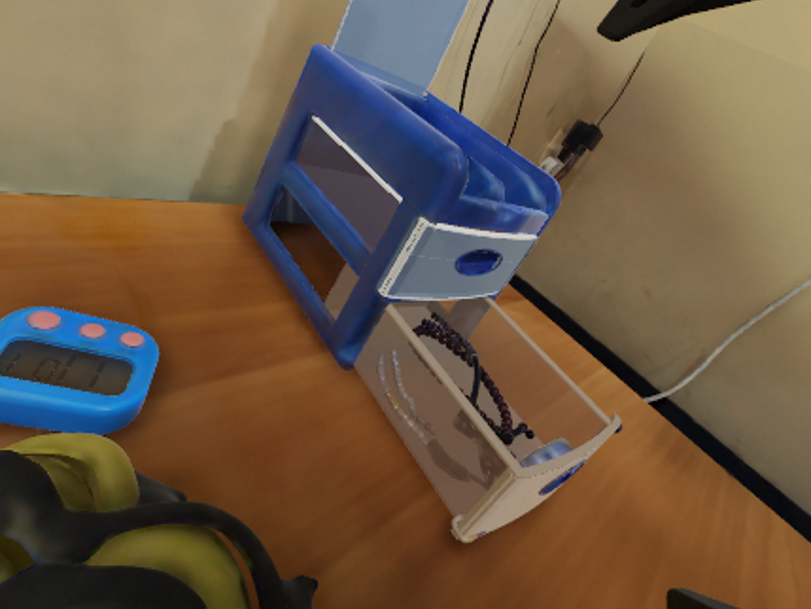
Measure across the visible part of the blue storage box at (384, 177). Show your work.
Physical size ≈ 22.2 cm
Endpoints: (249, 199), (521, 156)
Size in pixels = √((521 - 249)² + (199 - 156)²) = 275 px
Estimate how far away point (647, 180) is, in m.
0.973
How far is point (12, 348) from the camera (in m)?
0.210
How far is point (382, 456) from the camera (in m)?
0.276
